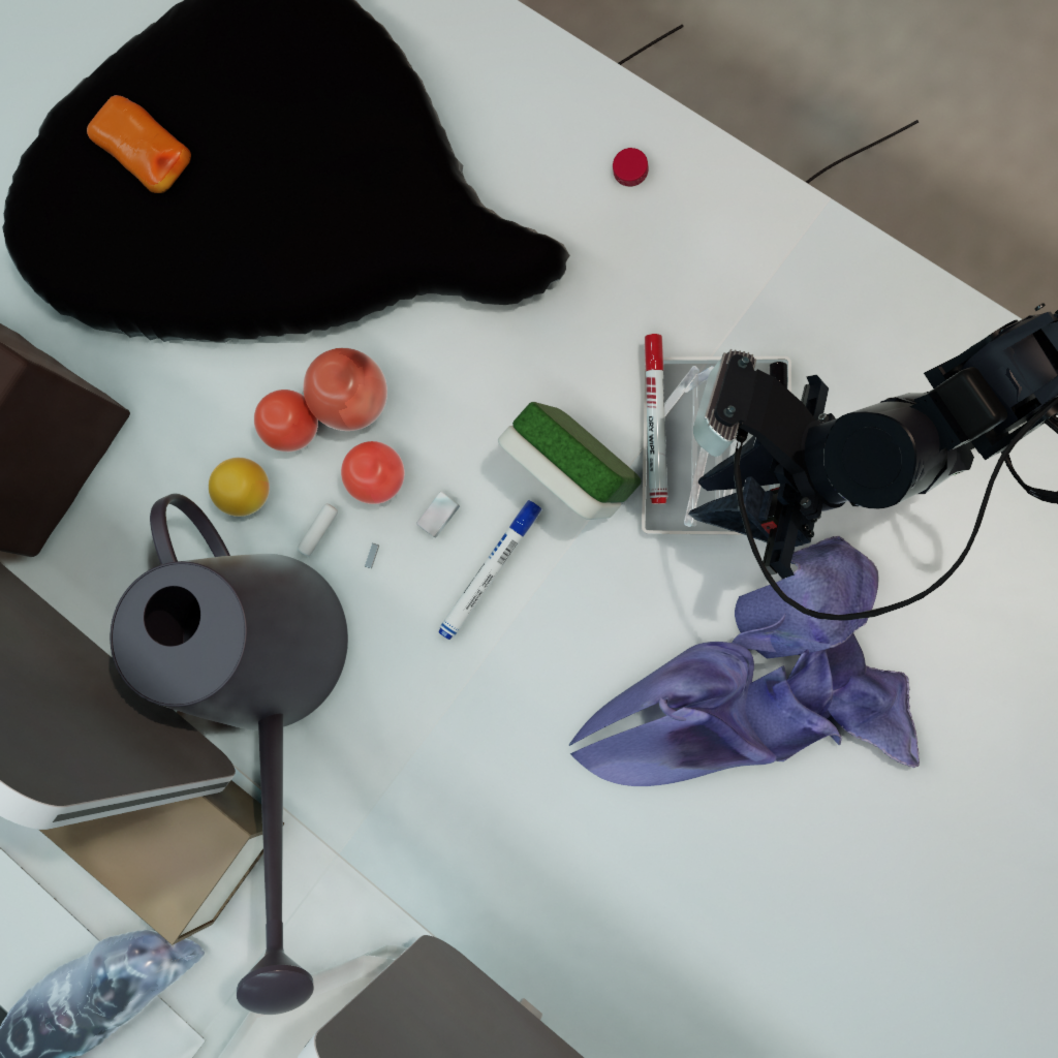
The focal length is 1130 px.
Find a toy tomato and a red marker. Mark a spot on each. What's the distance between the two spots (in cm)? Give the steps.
Toy tomato: pixel (348, 397), depth ≈ 93.8 cm
Red marker: pixel (653, 432), depth ≈ 94.6 cm
Difference across the image ≈ 25.5 cm
Depth difference = 94.6 − 93.8 = 0.8 cm
Distance = √(difference across the image² + depth difference²) = √(25.5² + 0.8²) = 25.5 cm
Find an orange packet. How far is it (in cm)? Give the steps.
Pixel: (149, 137)
Edges: (121, 164), (157, 123)
Size in the image = √((157 − 121)² + (164 − 123)²) = 55 px
Actual size ≈ 4.7 cm
Depth = focal length × actual size ÷ size in the image = 1130 × 4.7 ÷ 55 = 96.6 cm
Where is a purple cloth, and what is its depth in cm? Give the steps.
Pixel: (775, 728)
Edges: (623, 691), (901, 671)
Size in the image = √((901 − 623)² + (691 − 671)²) = 279 px
Actual size ≈ 22.5 cm
Depth = focal length × actual size ÷ size in the image = 1130 × 22.5 ÷ 279 = 91.1 cm
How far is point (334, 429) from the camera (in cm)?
101.2
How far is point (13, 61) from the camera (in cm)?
110.9
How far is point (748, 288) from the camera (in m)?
0.974
